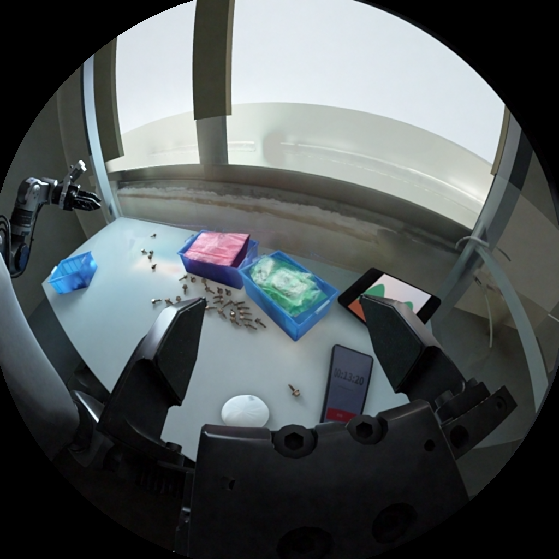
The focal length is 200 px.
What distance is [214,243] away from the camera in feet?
1.182

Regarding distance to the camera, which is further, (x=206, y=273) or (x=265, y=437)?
(x=206, y=273)

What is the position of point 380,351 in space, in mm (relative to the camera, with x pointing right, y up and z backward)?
(46, -32, -79)

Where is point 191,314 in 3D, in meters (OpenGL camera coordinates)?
(-0.037, -0.015, -0.079)

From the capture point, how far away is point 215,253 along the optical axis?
1.127 feet

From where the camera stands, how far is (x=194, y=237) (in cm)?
39.7

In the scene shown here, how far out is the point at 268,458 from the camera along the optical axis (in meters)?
0.017

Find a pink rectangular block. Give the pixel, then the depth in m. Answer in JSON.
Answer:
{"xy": [212, 247], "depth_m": 0.353}

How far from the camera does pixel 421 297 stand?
0.958 ft

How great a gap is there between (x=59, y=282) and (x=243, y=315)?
52.2 centimetres

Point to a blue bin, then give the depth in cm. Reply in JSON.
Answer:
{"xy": [286, 325], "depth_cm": 28.2}

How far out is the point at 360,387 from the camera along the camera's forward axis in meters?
0.231

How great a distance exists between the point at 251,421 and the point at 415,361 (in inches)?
8.10

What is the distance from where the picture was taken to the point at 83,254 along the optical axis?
1.193 feet

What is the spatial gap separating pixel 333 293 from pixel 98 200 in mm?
613

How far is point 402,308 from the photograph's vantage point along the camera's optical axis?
70mm

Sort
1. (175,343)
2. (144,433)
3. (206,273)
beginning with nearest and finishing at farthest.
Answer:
1. (144,433)
2. (175,343)
3. (206,273)

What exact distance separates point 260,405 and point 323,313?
0.169 metres

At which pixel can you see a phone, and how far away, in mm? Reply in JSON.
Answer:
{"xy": [349, 396], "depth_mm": 223}

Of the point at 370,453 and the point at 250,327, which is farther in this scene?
the point at 250,327
